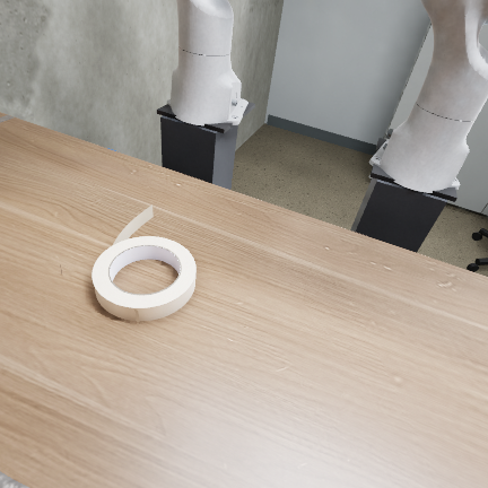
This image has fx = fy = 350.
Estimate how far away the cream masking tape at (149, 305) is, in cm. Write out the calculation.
True size ≈ 11.3 cm
Edge pixels: (92, 278), (195, 278)
Apparent size = 195 - 92 = 103 px
Distance = focal length × true size / apparent size = 350 × 11.3 / 103 = 38.4 cm
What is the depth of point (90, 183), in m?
0.56
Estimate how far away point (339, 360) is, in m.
0.38
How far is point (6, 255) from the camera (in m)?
0.43
